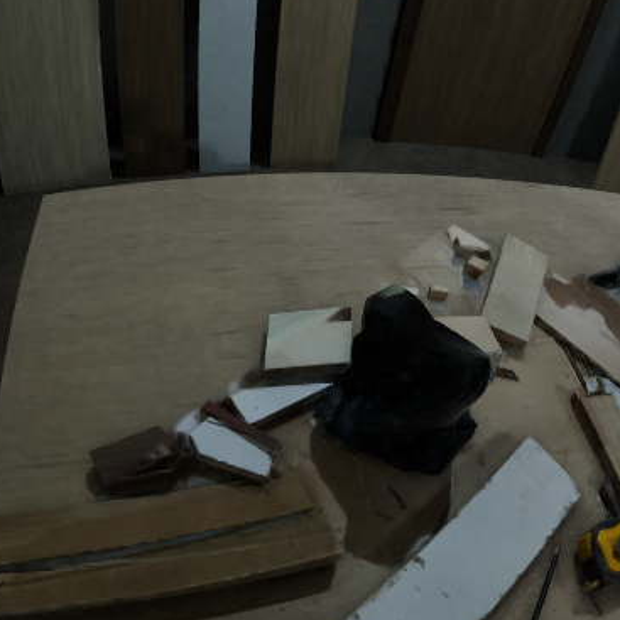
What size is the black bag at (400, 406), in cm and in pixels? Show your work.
True size ≈ 16.5 cm
Edges: (376, 459), (440, 322)
Apparent size = sqrt((440 - 376)^2 + (459 - 322)^2) = 151 px
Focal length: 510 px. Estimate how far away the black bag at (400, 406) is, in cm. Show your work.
Distance = focal length * true size / apparent size = 510 * 16.5 / 151 = 55.7 cm
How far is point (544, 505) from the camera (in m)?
0.537
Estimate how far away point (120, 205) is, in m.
0.768
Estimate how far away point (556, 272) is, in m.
0.817
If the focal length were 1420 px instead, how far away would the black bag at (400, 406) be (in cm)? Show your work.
Distance = focal length * true size / apparent size = 1420 * 16.5 / 151 = 155.2 cm
